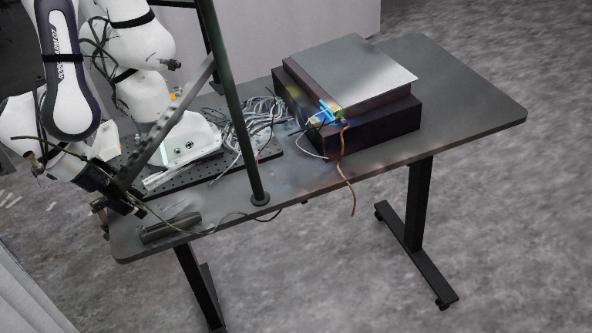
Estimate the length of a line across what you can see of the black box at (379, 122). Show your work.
Actual size: about 10.1 cm
Endpoints: (374, 108), (386, 141)
Size in the image = sqrt((386 - 374)^2 + (141 - 108)^2) = 35 px
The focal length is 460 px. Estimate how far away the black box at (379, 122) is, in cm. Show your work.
Depth = focal length * actual size / size in the image = 460 * 10.1 / 35 = 132.7 cm
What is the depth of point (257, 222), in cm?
242.9
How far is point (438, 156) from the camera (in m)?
2.677
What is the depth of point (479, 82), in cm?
146.1
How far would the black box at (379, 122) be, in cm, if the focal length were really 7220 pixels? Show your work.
Depth = focal length * actual size / size in the image = 7220 * 10.1 / 35 = 2083.5 cm
